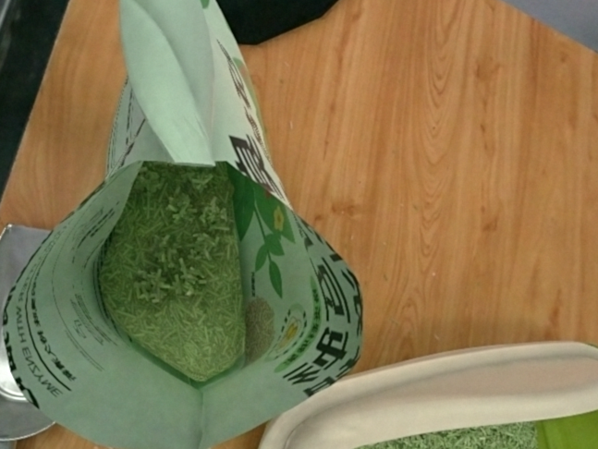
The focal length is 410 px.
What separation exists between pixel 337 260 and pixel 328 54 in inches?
13.84

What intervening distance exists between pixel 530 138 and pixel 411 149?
175 millimetres

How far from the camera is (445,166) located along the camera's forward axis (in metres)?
0.468

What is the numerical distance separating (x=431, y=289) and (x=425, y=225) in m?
0.067

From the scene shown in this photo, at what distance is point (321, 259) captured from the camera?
0.148 metres

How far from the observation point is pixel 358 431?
0.831ft

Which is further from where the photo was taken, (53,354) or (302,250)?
(302,250)

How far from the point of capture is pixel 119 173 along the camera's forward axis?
0.531 ft

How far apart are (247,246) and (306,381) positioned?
0.129 m

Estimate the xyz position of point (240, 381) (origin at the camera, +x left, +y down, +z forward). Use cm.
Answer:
(2.8, 7.5, 18.6)

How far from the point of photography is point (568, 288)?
0.508m

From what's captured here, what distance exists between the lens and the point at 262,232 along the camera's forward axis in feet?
0.798

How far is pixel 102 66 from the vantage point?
338mm

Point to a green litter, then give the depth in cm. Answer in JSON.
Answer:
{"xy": [156, 279], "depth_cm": 22.5}

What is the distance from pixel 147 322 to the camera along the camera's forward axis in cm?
22.5

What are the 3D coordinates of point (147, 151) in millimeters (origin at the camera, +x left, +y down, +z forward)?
(41, -20, 108)

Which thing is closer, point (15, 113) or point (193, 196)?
point (193, 196)

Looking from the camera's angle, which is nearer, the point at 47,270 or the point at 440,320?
the point at 47,270
